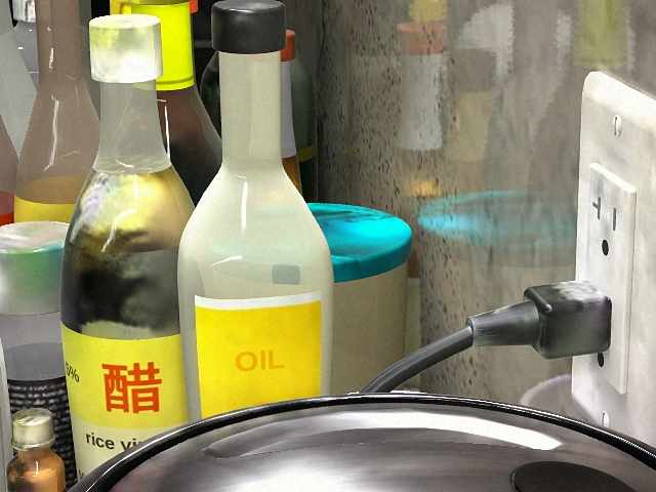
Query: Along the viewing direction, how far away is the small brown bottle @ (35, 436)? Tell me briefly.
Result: Close to 72.2 centimetres.
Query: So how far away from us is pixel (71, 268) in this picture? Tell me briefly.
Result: Looks like 69.9 centimetres.
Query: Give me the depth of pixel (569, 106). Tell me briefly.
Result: Roughly 54.9 centimetres.
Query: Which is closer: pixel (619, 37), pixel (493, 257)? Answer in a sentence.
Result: Pixel (619, 37) is in front.
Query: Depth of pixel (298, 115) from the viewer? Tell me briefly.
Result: 93.1 centimetres from the camera.
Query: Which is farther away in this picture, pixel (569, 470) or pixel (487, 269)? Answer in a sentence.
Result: That's pixel (487, 269).
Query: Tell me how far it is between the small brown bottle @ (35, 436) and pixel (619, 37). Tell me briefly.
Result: roughly 34.7 centimetres
